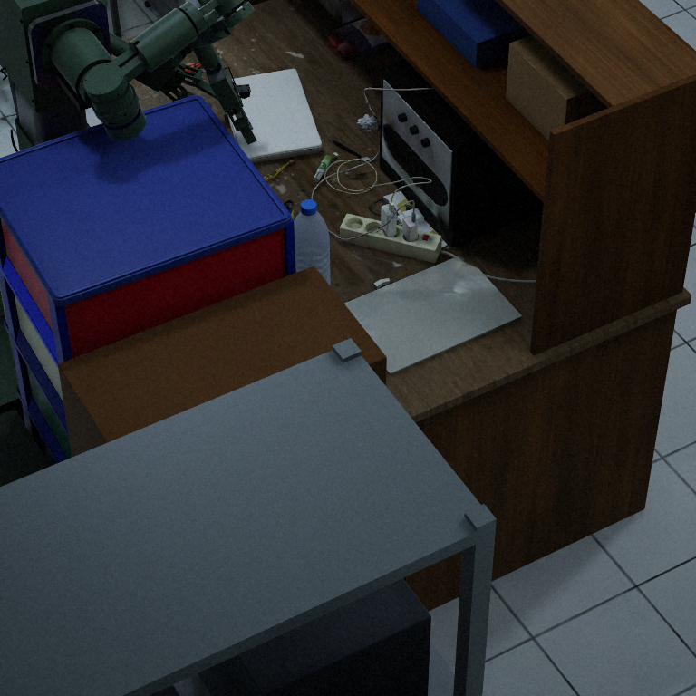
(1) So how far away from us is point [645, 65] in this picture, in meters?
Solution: 4.04 m
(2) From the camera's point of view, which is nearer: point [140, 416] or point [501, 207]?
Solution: point [140, 416]
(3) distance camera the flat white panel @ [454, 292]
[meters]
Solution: 4.46 m
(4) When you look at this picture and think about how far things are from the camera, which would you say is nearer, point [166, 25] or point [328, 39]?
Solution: point [166, 25]
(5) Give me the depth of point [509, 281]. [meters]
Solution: 4.49 m
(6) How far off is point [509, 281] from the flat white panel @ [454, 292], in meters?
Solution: 0.13 m
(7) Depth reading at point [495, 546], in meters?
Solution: 4.76 m
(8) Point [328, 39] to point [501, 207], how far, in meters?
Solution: 0.81 m
